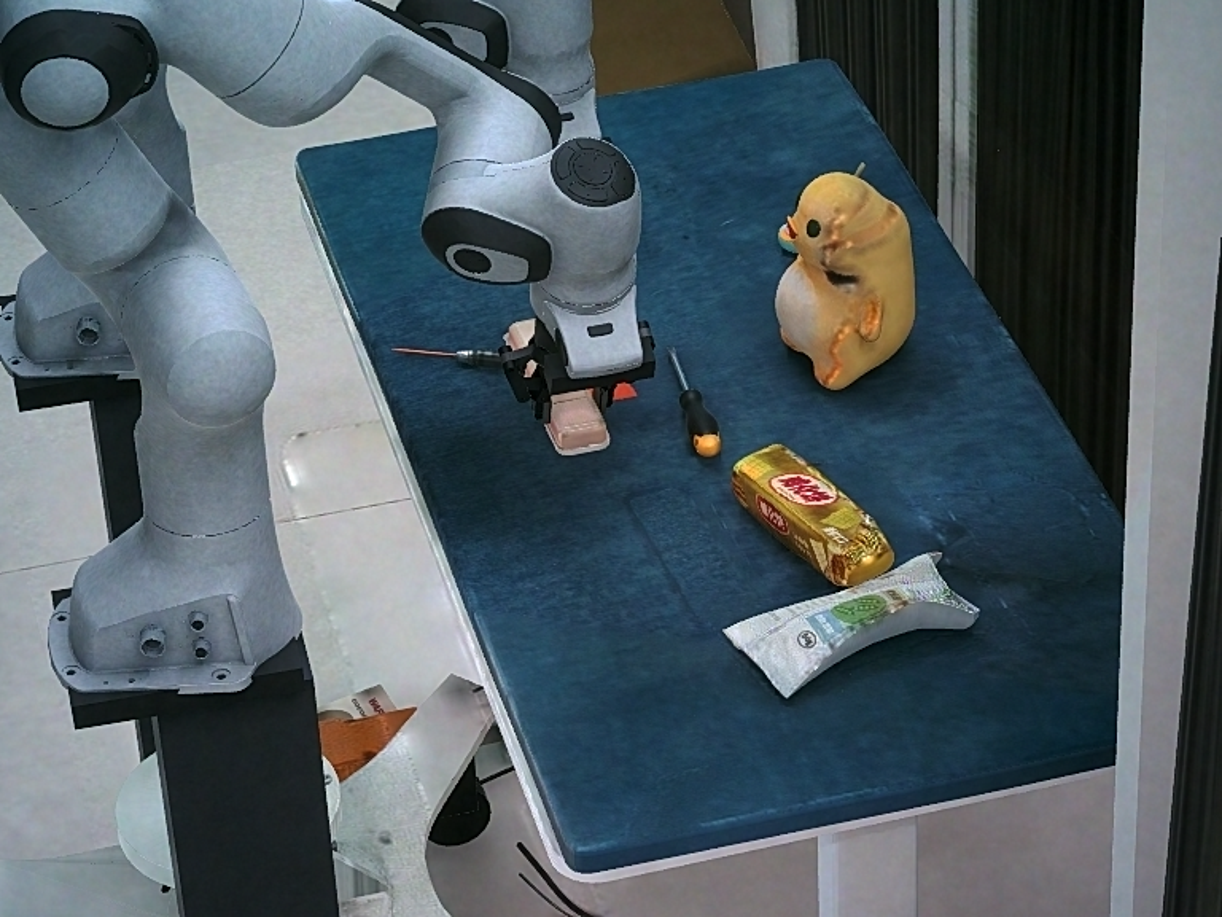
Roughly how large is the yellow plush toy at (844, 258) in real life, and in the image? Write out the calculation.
Physical size ≈ 20.7 cm
Endpoints: (844, 173), (844, 388)
Apparent size = 388 - 173 = 215 px
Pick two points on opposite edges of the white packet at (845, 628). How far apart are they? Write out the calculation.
Physical size ≈ 18.4 cm
Endpoints: (756, 663), (948, 588)
Apparent size = sqrt((948 - 756)^2 + (663 - 588)^2) = 206 px
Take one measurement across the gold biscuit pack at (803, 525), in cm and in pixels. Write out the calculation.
Physical size ≈ 7.0 cm
Endpoints: (786, 546), (836, 488)
Apparent size = sqrt((836 - 786)^2 + (546 - 488)^2) = 77 px
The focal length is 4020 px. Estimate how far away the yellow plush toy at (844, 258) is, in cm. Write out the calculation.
Depth = focal length * physical size / apparent size = 4020 * 20.7 / 215 = 387.0 cm
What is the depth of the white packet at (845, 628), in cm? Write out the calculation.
Depth = focal length * physical size / apparent size = 4020 * 18.4 / 206 = 359.1 cm
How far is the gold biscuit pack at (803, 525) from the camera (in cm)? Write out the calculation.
Depth = focal length * physical size / apparent size = 4020 * 7.0 / 77 = 365.5 cm
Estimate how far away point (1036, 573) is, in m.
3.613
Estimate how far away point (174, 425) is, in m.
3.347
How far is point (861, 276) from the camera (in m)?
3.800
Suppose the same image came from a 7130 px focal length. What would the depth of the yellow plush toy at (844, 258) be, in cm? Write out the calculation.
Depth = focal length * physical size / apparent size = 7130 * 20.7 / 215 = 686.5 cm
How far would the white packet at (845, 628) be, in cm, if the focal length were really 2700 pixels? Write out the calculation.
Depth = focal length * physical size / apparent size = 2700 * 18.4 / 206 = 241.2 cm
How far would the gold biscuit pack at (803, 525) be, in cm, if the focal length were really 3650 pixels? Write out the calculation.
Depth = focal length * physical size / apparent size = 3650 * 7.0 / 77 = 331.8 cm
